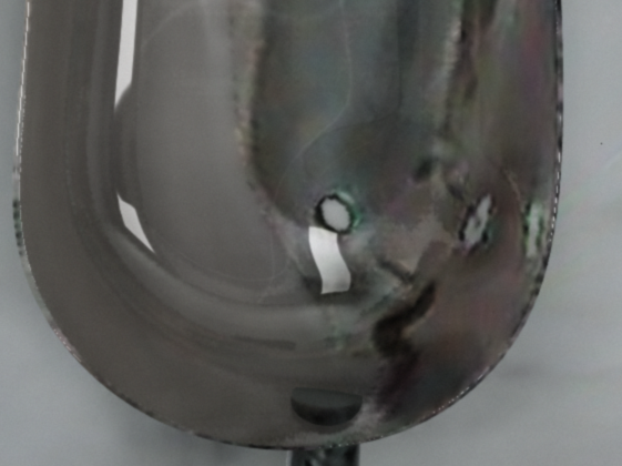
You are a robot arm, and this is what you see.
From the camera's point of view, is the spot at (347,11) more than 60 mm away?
Yep.
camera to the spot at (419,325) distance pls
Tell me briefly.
The camera is 131 mm from the spot at (419,325).
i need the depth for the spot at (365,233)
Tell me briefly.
It's roughly 140 mm from the lens.
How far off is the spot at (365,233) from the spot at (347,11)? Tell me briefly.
Straight line: 53 mm.
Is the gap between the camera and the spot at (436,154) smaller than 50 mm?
Nope.
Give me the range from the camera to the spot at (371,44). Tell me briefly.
126 mm or so.
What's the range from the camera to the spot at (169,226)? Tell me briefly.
The camera is 129 mm from the spot at (169,226).
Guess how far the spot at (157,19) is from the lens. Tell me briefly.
It's about 115 mm away.
